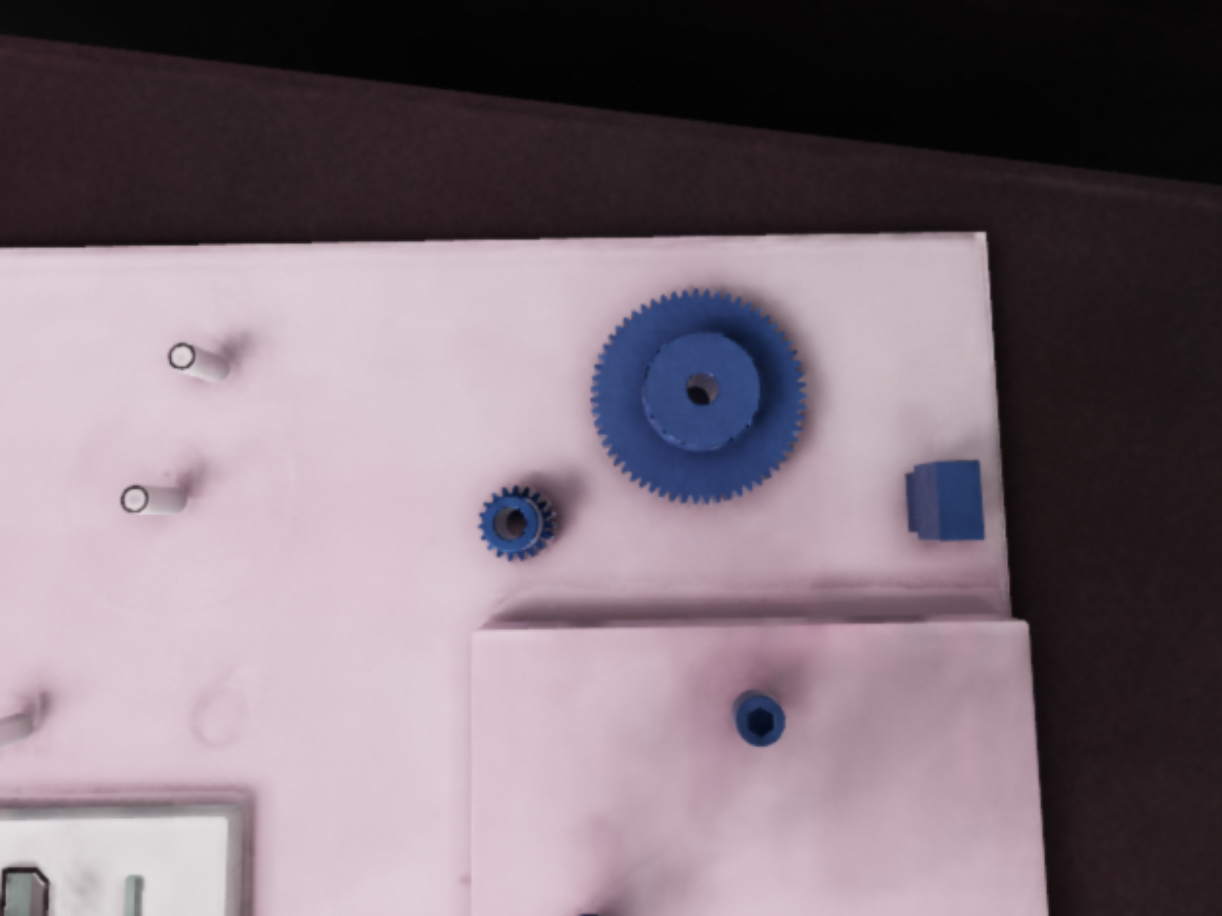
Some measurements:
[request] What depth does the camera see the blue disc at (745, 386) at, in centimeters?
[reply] I'd estimate 19.6 cm.
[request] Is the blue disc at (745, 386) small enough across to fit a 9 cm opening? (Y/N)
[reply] Y
